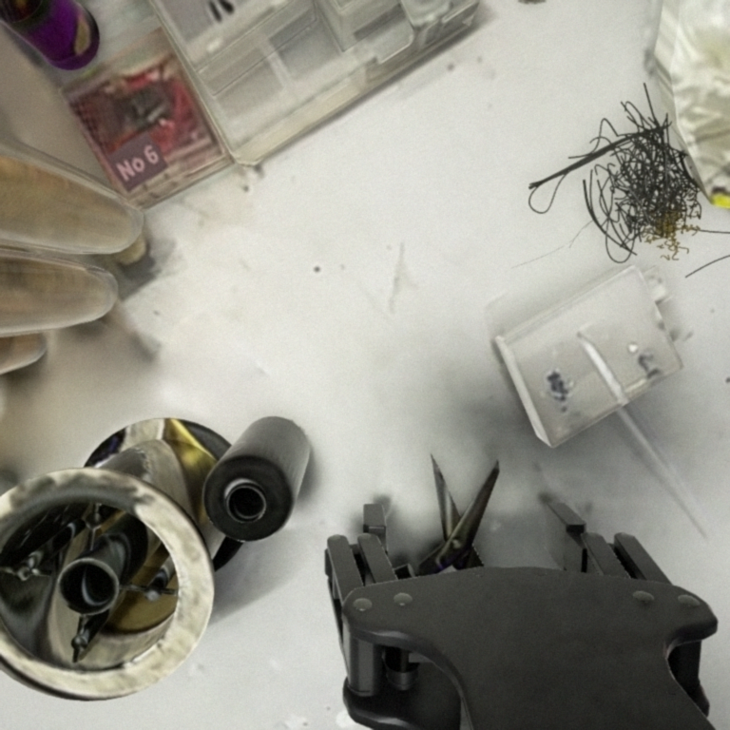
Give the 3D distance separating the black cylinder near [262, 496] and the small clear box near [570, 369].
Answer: ~12.3 cm.
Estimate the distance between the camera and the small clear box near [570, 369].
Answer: ~19.4 cm.
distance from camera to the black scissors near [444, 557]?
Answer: ~21.5 cm.
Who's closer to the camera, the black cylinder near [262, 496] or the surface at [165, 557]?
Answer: The black cylinder near [262, 496].
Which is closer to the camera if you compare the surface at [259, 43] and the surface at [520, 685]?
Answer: The surface at [520, 685].
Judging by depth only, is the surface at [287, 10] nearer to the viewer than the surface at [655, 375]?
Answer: Yes.
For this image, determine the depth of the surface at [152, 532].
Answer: ~18.1 cm.
